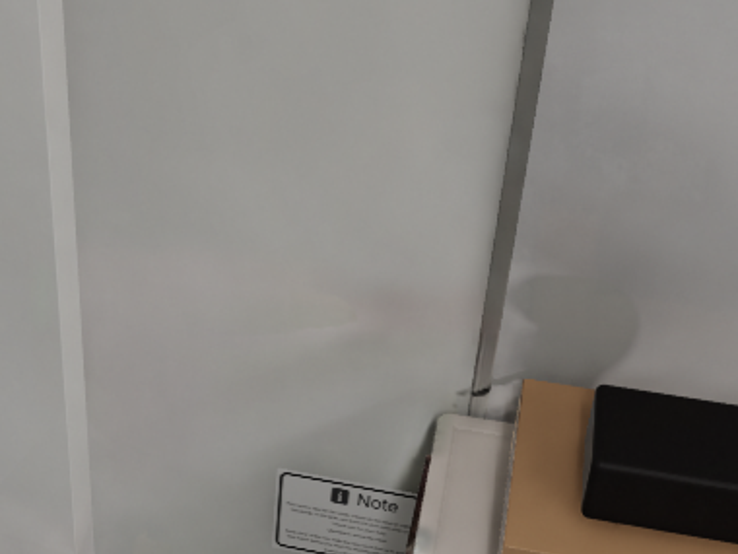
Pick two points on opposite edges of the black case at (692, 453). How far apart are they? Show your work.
True size ~ 13.4 cm
Edges: (680, 534), (701, 400)
Apparent size = sqrt((701 - 680)**2 + (534 - 400)**2) = 136 px
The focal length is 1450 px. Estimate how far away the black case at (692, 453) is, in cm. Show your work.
Distance = focal length * true size / apparent size = 1450 * 13.4 / 136 = 142.9 cm
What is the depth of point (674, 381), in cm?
155.8
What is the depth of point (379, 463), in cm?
174.6
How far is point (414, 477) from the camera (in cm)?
174.6
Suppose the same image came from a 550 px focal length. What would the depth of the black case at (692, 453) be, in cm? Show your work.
Distance = focal length * true size / apparent size = 550 * 13.4 / 136 = 54.2 cm
